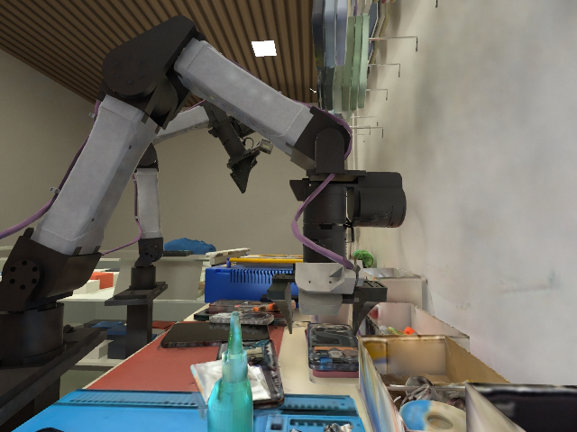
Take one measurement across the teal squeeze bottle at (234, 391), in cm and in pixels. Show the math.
True size ≈ 3.0 cm
Opposite edges: (212, 391), (251, 391)
Size in the image = 251 - 212 = 39 px
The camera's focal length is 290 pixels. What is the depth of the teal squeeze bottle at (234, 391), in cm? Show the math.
Depth = focal length · true size / size in the image = 290 · 3.0 / 39 = 22.3 cm
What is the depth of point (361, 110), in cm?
115.5
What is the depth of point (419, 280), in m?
0.515
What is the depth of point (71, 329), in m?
0.444
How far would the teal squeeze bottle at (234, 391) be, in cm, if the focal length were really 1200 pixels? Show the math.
Depth = focal length · true size / size in the image = 1200 · 3.0 / 39 = 92.3 cm
